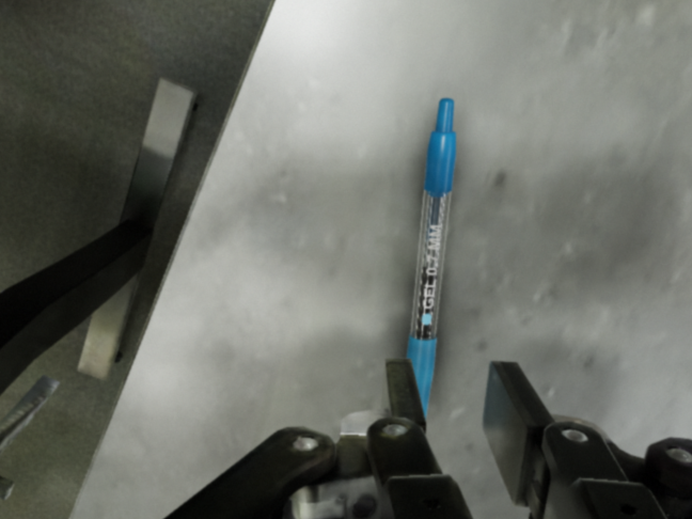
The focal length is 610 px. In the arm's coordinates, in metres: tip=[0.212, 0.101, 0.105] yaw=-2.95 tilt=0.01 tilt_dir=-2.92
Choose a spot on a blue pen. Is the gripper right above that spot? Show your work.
Blue pen: at (437, 203)
Going straight down, the gripper lands at: (415, 305)
Error right in the image ≈ 0.004 m
Error up in the image ≈ 0.041 m
Image right, in the arm's axes = (cos(yaw), sin(yaw)) = (cos(-2.95), sin(-2.95)) = (-0.982, -0.190)
Image up, in the arm's axes = (-sin(yaw), cos(yaw)) = (0.190, -0.982)
Move = error right * image right + error up * image up = 0.004 * (-0.982, -0.190) + 0.041 * (0.190, -0.982) = (0.004, -0.041) m
New position = tip + move = (0.212, 0.101) + (0.004, -0.041) = (0.216, 0.060) m
Distance to move = sqrt(0.004^2 + (-0.041)^2) = 0.041 m
Lined up (within 0.02 m)? 0.041 >= 0.02, so no
